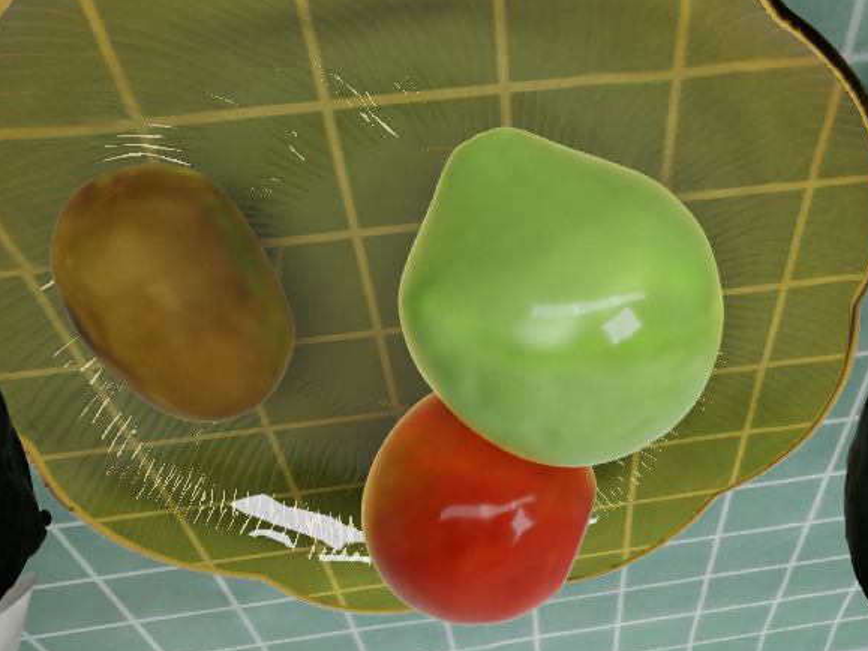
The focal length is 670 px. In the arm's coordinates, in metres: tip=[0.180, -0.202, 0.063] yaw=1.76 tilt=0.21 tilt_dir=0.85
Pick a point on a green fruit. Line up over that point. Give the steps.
Green fruit: at (541, 245)
Going straight down, the gripper lands at: (419, 80)
Gap right in the image ≈ 0.022 m
Gap up in the image ≈ -0.013 m
Image right, in the arm's axes = (cos(yaw), sin(yaw)) = (cos(1.76), sin(1.76)) = (-0.188, 0.982)
Image up, in the arm's axes = (-sin(yaw), cos(yaw)) = (-0.982, -0.188)
Move = gap right × image right + gap up × image up = 0.022 × (-0.188, 0.982) + (-0.013) × (-0.982, -0.188) = (0.009, 0.024) m
New position = tip + move = (0.180, -0.202) + (0.009, 0.024) = (0.189, -0.178) m
Distance to move = √(0.009² + 0.024²) = 0.026 m
Lined up before the move (within 0.02 m)? 0.026 ≥ 0.02, so no
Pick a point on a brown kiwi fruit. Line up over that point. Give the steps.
Brown kiwi fruit: at (122, 258)
Going straight down, the gripper lands at: (419, 80)
Gap right in the image ≈ -0.065 m
Gap up in the image ≈ -0.019 m
Image right, in the arm's axes = (cos(yaw), sin(yaw)) = (cos(1.76), sin(1.76)) = (-0.188, 0.982)
Image up, in the arm's axes = (-sin(yaw), cos(yaw)) = (-0.982, -0.188)
Move = gap right × image right + gap up × image up = -0.065 × (-0.188, 0.982) + (-0.019) × (-0.982, -0.188) = (0.031, -0.060) m
New position = tip + move = (0.180, -0.202) + (0.031, -0.060) = (0.211, -0.262) m
Distance to move = √(0.031² + (-0.060)²) = 0.068 m
Lined up before the move (within 0.02 m)? 0.068 ≥ 0.02, so no
